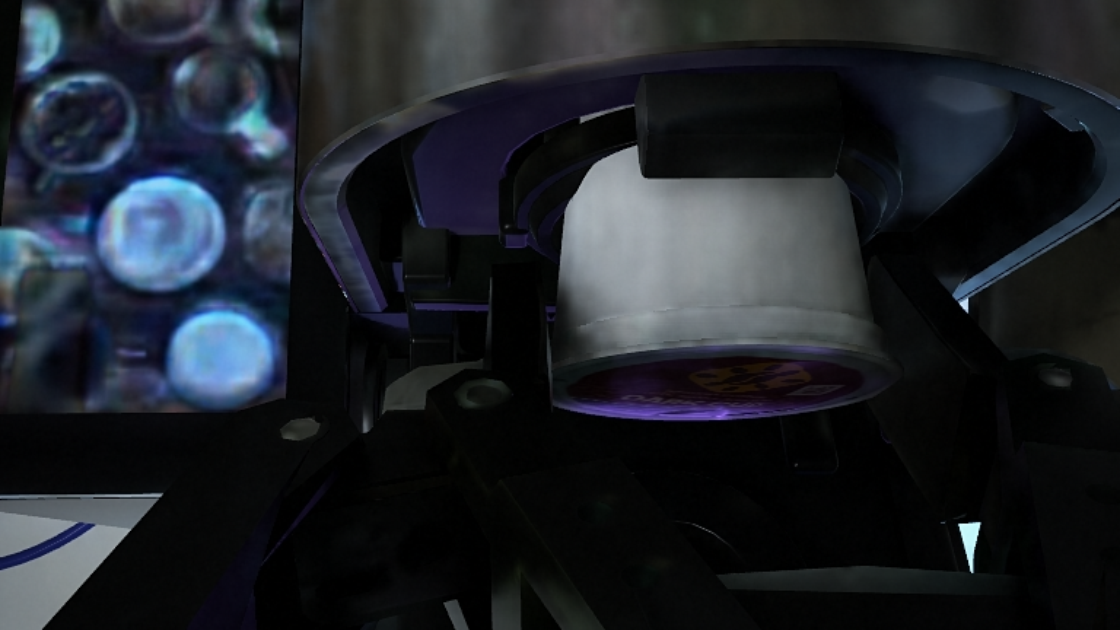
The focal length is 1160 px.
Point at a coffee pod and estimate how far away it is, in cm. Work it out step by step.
Position in the image: (651, 277)
Edges: (558, 274), (871, 309)
Apparent span = sqrt((871 - 558)^2 + (309 - 274)^2) = 315 px
Actual span ≈ 4.1 cm
Distance = focal length * actual span / apparent span = 1160 * 4.1 / 315 = 15.1 cm
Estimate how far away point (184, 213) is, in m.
0.232
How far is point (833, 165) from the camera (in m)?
0.143
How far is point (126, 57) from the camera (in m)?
0.238
